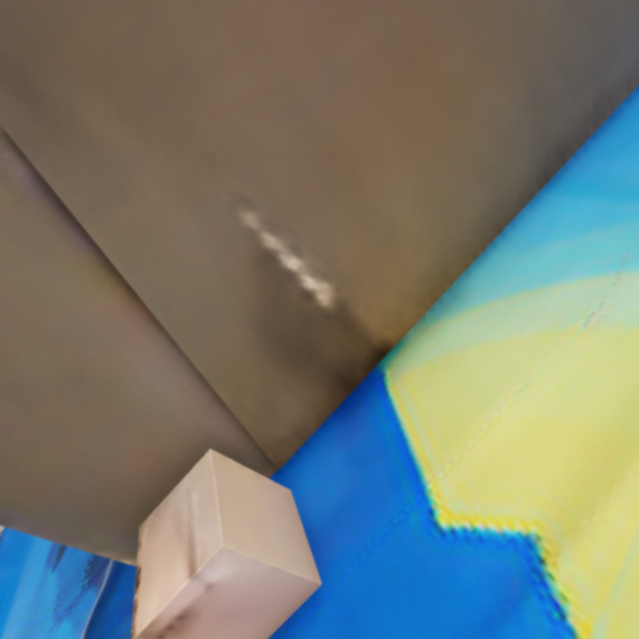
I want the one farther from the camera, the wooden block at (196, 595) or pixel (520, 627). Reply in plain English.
I'd go with the wooden block at (196, 595).
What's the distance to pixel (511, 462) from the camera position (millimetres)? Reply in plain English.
Somewhere near 141 millimeters.
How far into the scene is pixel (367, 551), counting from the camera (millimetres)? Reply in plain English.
159 millimeters or so.
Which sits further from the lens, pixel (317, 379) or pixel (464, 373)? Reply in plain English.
Pixel (317, 379) is further away.
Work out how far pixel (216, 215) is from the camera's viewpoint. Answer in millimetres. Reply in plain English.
149 millimeters.
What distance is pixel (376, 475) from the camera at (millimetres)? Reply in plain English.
Looks like 176 millimeters.
